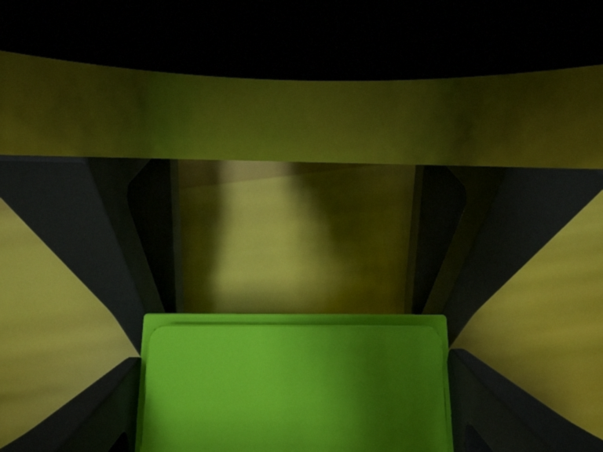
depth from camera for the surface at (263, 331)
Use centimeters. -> 10.5cm
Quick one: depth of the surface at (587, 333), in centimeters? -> 16.2cm
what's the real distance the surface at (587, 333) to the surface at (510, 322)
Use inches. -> 0.9in
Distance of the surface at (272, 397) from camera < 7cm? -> nope
